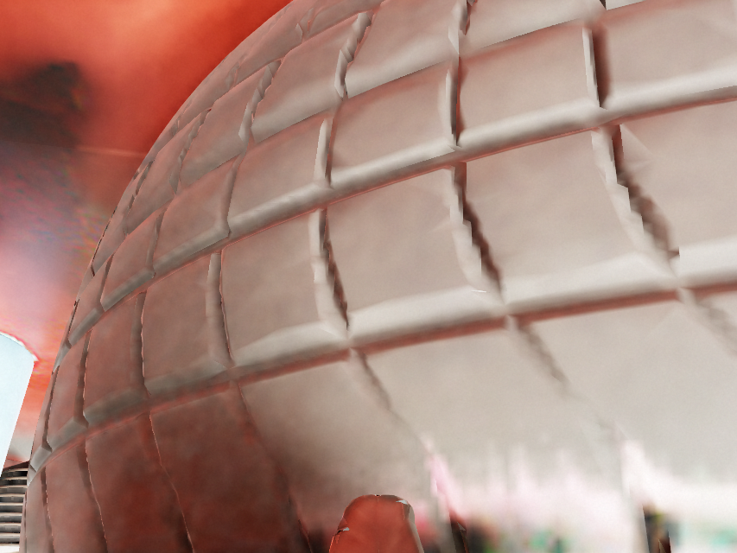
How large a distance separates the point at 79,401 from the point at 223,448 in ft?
0.245

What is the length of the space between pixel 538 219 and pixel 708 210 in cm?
2.8

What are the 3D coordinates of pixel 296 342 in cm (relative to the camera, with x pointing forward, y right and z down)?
(15.2, -1.5, 1.4)

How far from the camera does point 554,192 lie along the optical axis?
5.23 inches

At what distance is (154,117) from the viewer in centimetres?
32.7

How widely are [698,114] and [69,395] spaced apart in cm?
18.1

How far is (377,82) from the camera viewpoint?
0.570ft

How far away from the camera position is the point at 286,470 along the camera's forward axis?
0.466 feet

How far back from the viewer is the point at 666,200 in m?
0.124

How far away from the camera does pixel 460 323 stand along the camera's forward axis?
134 millimetres

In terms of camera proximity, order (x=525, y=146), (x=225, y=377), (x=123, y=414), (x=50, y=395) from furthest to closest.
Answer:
(x=50, y=395), (x=123, y=414), (x=225, y=377), (x=525, y=146)

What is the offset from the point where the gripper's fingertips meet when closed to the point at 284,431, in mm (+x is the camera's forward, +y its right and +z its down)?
(46, -18, -3)

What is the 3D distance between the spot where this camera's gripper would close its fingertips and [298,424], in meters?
0.047

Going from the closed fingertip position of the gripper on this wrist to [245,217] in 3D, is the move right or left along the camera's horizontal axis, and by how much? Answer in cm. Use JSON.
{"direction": "left", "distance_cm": 3.1}

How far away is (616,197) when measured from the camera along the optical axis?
0.128 meters

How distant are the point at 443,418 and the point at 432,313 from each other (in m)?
0.020

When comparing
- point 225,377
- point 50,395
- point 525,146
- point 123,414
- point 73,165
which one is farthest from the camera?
point 73,165

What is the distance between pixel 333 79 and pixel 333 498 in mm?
101

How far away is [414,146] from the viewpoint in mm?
154

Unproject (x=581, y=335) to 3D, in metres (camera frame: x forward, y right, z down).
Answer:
(0.121, 0.036, 0.010)

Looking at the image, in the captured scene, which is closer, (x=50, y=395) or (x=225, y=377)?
(x=225, y=377)

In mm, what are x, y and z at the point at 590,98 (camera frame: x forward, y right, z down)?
(140, 43, -34)

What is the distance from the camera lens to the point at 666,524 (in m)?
0.110

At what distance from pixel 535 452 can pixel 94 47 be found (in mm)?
250

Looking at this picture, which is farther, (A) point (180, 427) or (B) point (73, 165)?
(B) point (73, 165)

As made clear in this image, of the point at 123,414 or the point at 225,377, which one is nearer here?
the point at 225,377
